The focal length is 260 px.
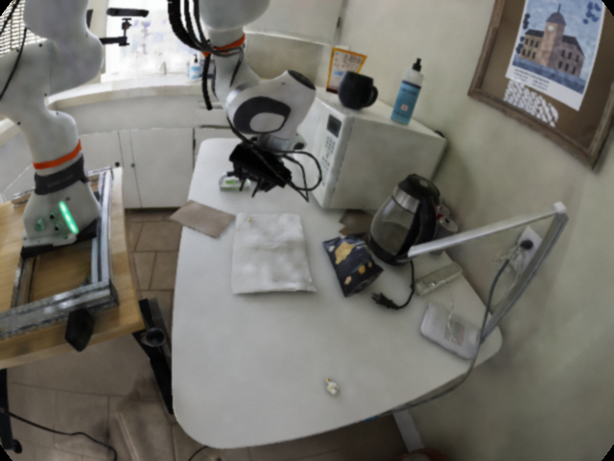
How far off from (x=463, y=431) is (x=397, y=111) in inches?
43.32

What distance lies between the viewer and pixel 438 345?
0.491 metres

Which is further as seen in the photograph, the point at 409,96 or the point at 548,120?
the point at 409,96

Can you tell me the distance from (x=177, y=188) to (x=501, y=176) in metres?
1.831

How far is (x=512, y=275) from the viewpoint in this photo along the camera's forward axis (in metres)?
0.535

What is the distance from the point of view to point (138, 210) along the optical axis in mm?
1723

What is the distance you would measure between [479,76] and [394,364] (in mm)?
817

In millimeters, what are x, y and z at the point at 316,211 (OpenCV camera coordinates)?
(28, -58, 802)

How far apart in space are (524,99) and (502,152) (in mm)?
168

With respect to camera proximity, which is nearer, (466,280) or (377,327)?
(377,327)

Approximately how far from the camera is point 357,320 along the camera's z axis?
0.517m

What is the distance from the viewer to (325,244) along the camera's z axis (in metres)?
0.671

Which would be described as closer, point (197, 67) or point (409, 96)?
point (409, 96)

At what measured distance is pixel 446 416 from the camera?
0.685 meters

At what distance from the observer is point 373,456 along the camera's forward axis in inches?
31.40

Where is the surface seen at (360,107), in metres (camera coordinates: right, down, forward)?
(0.156, -0.362, 0.688)

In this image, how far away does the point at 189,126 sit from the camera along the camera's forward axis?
4.641ft
